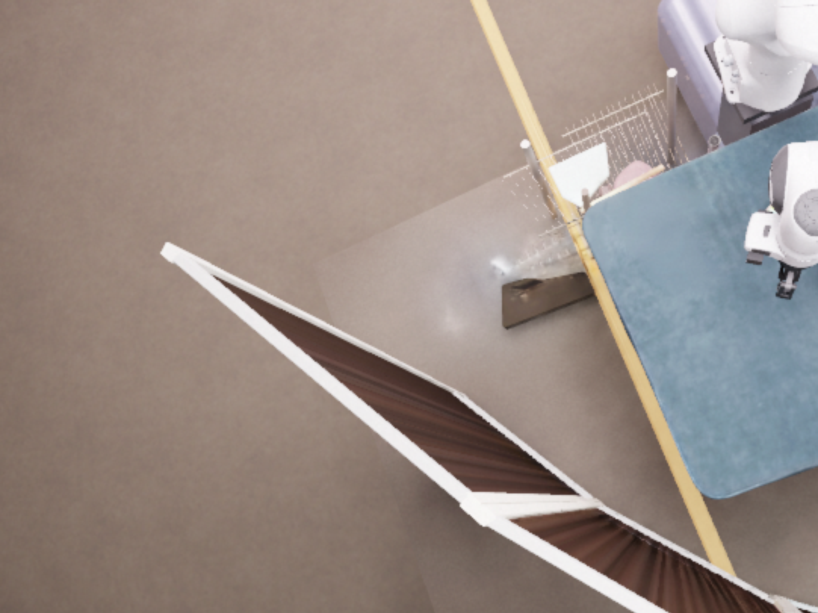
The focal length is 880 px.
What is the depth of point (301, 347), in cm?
116.9
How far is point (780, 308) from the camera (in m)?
1.871
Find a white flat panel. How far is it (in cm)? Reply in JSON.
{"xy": [587, 173], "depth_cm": 233.9}
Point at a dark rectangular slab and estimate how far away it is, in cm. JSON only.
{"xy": [519, 309], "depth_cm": 274.2}
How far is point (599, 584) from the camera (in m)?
0.912
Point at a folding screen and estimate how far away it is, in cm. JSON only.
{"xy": [628, 574], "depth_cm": 113.9}
